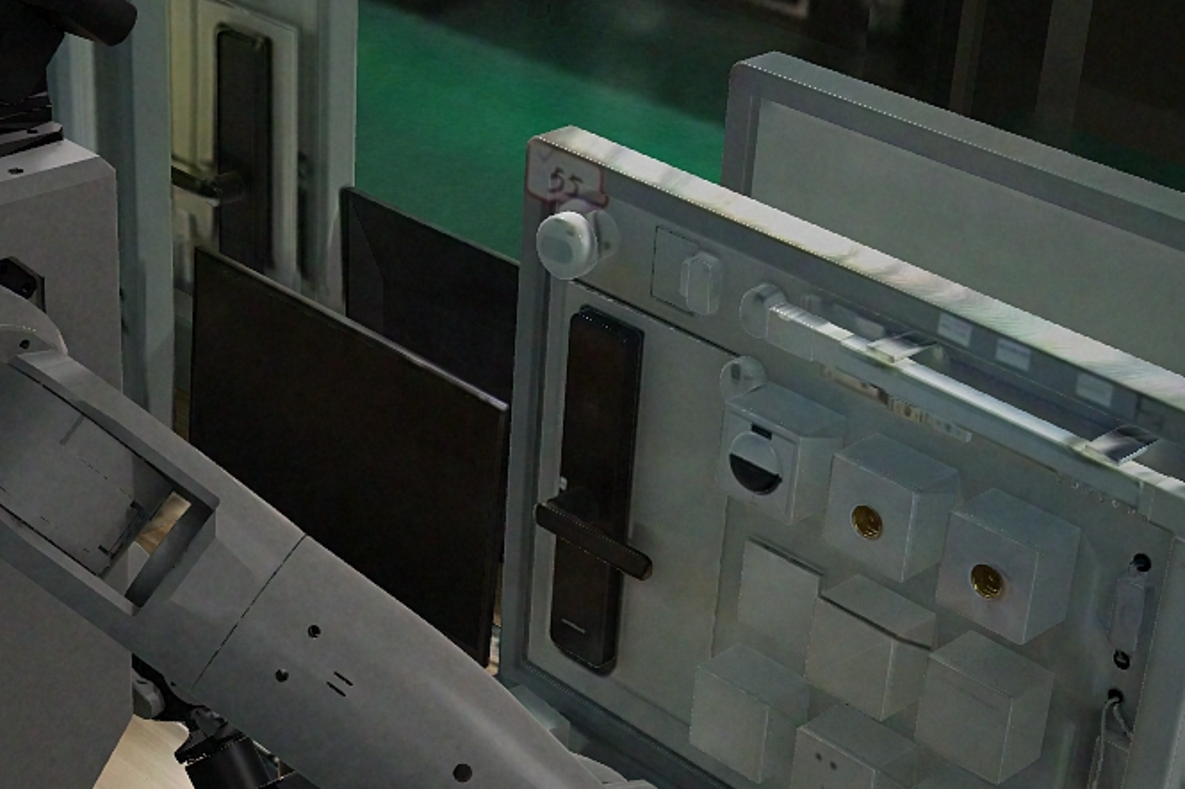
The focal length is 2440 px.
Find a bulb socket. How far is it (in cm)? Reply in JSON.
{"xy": [982, 567], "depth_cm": 195.1}
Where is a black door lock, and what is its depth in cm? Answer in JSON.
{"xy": [588, 574], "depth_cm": 234.8}
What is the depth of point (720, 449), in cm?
210.8
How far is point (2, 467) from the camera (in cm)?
134.9
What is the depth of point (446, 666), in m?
1.379
